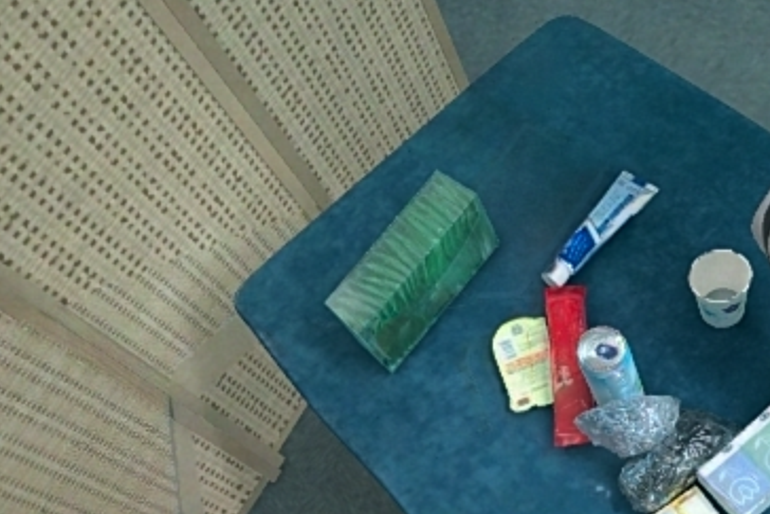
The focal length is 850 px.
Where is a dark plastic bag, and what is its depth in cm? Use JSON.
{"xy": [673, 438], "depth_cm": 96.0}
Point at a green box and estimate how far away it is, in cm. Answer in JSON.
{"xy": [396, 303], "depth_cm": 107.8}
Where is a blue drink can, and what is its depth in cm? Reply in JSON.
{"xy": [597, 354], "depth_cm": 92.4}
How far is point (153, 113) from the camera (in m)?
1.40
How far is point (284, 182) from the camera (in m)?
1.71
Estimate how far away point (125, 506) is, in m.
1.64
